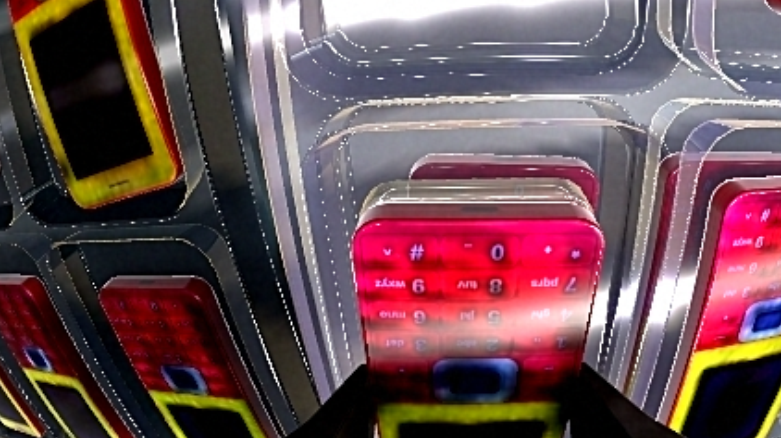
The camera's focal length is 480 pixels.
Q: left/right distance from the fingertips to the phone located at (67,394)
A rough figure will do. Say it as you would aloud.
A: left eight inches
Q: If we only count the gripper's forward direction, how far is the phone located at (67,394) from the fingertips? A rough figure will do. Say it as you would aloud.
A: one inch
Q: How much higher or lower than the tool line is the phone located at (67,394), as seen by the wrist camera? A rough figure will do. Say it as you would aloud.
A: down three inches
